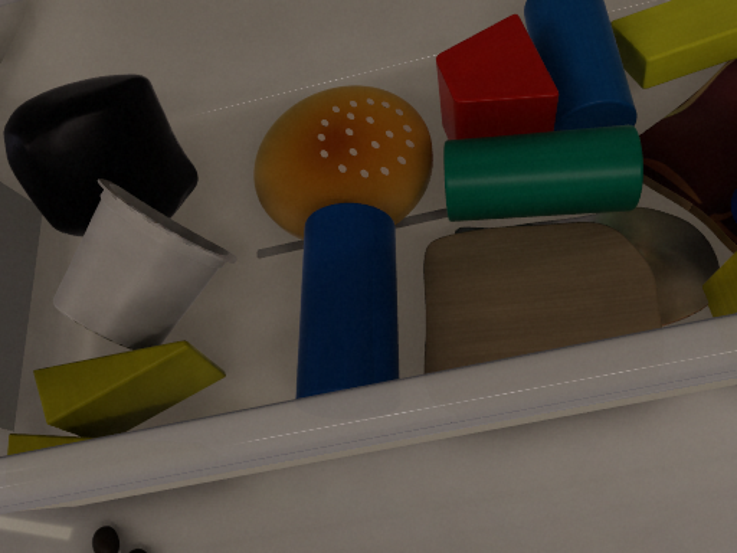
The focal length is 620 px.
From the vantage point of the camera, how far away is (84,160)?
206mm

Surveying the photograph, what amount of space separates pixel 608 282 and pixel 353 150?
9.7cm

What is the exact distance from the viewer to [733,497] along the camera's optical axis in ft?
0.561

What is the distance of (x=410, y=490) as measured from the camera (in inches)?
7.38

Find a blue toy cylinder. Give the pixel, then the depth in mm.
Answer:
[360,271], 185 mm

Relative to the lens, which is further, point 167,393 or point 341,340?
point 167,393

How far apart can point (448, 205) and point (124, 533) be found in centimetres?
14.8

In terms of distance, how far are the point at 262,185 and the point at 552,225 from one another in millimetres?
104

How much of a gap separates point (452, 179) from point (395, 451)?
0.087 m

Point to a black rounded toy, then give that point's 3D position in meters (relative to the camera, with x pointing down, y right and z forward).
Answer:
[108,140], at (-0.045, -0.087, 0.207)

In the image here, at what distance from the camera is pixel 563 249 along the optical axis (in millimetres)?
198

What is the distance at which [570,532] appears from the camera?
17.5 centimetres

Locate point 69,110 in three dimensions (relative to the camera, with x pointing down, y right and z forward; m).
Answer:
(-0.054, -0.097, 0.201)

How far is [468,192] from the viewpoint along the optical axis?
0.197m

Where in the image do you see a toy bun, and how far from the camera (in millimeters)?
[367, 151], 220 millimeters

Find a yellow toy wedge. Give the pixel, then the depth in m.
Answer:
(120, 392), 0.186 m

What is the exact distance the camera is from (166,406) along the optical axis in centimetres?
20.6

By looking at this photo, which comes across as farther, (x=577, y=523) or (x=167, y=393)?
(x=167, y=393)

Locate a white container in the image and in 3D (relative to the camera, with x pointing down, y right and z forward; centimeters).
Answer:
(128, 251), at (-0.8, -7.4, 19.2)

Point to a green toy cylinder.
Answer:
[511, 169]

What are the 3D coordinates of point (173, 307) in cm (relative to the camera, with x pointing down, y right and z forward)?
(1.0, -6.4, 20.2)

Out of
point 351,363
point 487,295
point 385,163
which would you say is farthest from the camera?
point 385,163

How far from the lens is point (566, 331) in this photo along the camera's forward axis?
0.186 m
